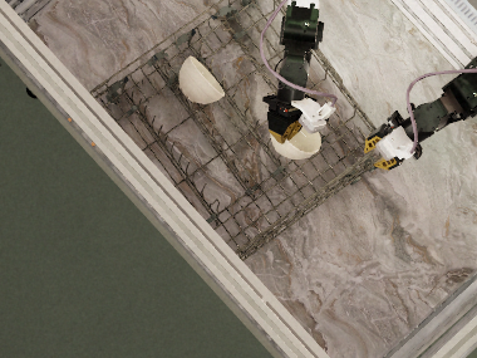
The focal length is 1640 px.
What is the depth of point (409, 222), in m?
3.684
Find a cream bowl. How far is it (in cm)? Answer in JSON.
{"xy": [192, 69], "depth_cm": 357.0}
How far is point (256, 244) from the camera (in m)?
3.503
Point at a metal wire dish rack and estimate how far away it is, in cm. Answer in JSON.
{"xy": [235, 14], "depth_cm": 370.0}
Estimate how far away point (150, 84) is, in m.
3.714
